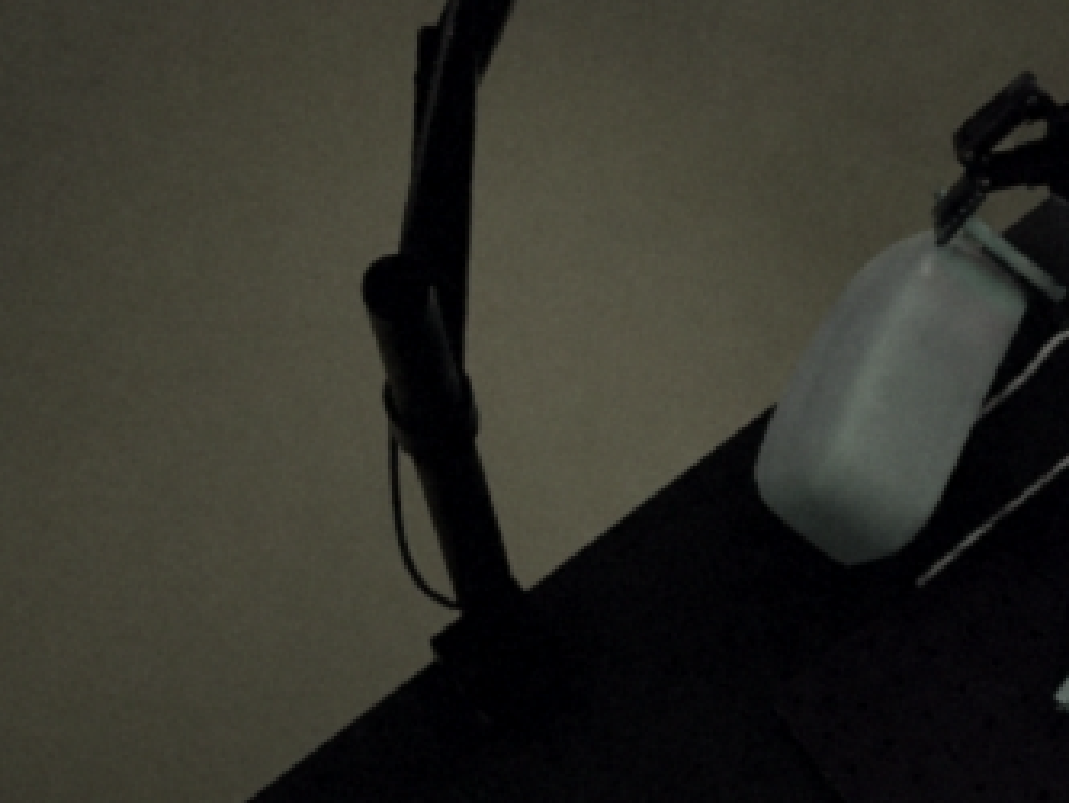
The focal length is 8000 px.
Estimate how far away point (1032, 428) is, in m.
4.542
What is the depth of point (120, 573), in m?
5.291
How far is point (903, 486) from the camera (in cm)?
442.5
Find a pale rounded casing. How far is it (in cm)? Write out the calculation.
Position in the image: (910, 383)
Edges: (805, 536), (991, 228)
Size in the image = sqrt((991 - 805)^2 + (536 - 228)^2) = 360 px
Real size ≈ 20.1 cm
Distance = focal length * real size / size in the image = 8000 * 20.1 / 360 = 446.7 cm
